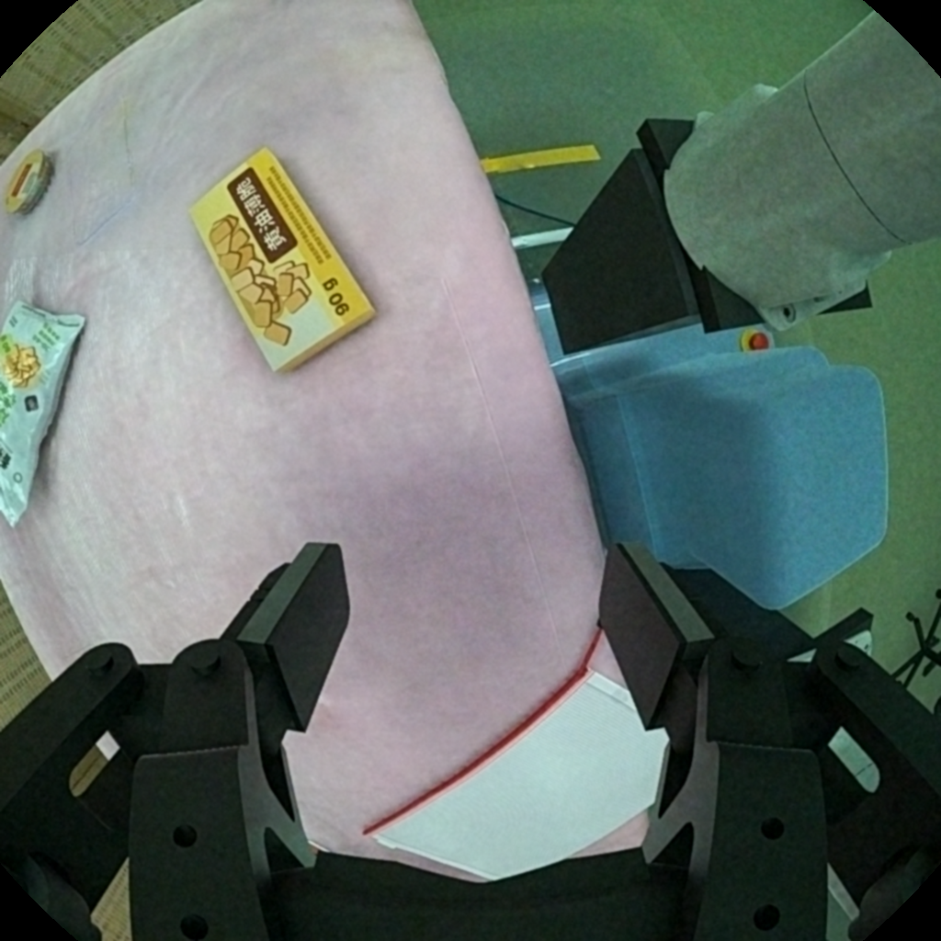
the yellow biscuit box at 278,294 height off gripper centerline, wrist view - Up 3.4 inches
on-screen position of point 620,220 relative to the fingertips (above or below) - Above
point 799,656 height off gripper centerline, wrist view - Down 8.7 inches
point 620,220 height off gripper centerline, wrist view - Up 6.5 inches
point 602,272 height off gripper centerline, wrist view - Up 5.0 inches
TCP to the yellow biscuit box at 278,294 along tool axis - 7.0 inches
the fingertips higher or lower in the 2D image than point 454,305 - Lower
